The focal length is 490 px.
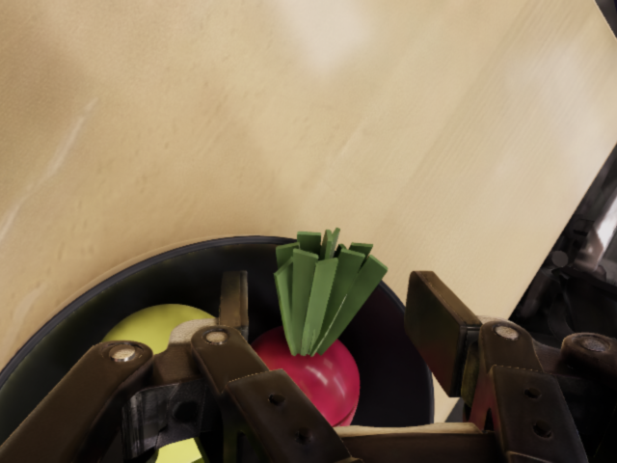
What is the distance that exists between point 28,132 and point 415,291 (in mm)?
147

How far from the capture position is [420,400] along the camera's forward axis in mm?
206

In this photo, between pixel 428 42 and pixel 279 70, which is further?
pixel 428 42

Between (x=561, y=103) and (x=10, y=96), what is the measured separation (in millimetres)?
288

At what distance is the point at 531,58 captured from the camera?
28.1 centimetres

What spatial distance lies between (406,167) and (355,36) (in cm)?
7.0

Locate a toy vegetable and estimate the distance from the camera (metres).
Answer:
(323, 308), 0.165 metres

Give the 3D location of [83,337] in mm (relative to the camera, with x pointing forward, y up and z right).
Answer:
(189, -41, -88)

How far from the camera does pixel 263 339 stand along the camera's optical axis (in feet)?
0.661

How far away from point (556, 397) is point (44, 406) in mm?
89

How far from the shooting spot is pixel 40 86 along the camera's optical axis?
17.4cm

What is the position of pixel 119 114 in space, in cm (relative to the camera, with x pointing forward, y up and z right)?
(18.8, 4.5, -7.3)

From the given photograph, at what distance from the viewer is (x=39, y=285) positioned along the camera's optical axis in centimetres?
18.6

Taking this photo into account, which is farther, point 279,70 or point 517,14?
point 517,14

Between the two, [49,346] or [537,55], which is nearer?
[49,346]

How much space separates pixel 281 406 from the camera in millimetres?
81

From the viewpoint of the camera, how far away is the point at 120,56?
18.4cm

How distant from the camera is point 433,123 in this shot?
10.18 inches
